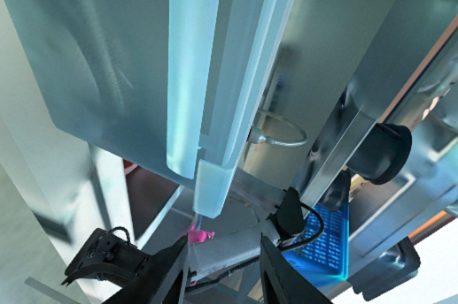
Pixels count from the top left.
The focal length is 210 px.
The depth at the tap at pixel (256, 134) is twenty-one inches.
In the plane perpendicular to the gripper's axis, the tool must move to align with pixel (215, 248) by one inch to the left and nine inches down.
The end effector points straight at pixel (118, 282) after shifting seven inches to the left and nine inches down.
To line the gripper up with the tap, it needs to move three inches to the right.
From the end effector fingertips to pixel (224, 254) it is twelve inches.
In the gripper's forward direction, the gap from the tips to pixel (118, 282) measures six inches.
